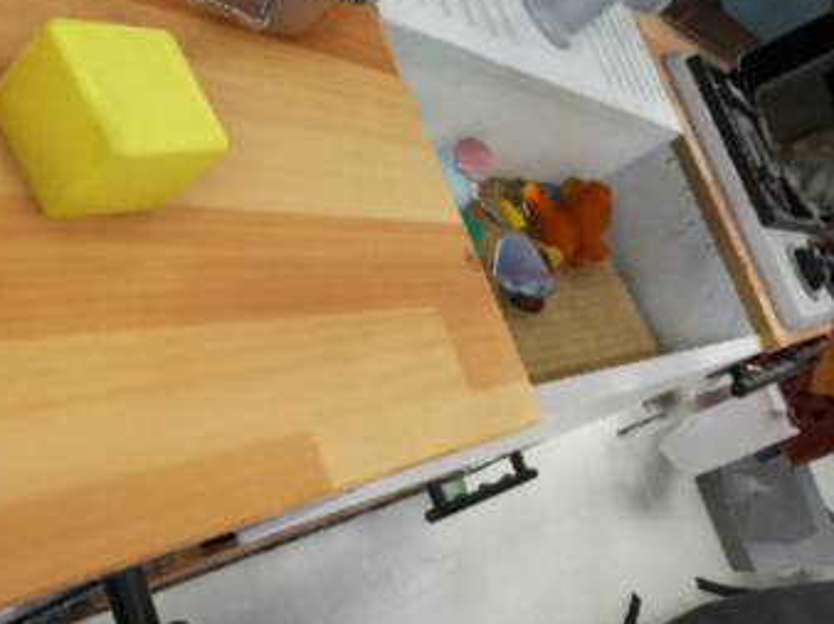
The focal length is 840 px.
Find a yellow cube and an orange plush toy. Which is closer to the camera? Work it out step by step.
Yellow cube: pixel (92, 136), depth ≈ 15.9 cm
Orange plush toy: pixel (576, 215), depth ≈ 54.6 cm
Compare the depths: 15.9 < 54.6
Closer to the camera: yellow cube
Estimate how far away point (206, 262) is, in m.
0.201
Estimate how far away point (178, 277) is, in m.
0.193
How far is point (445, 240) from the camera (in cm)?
28.9
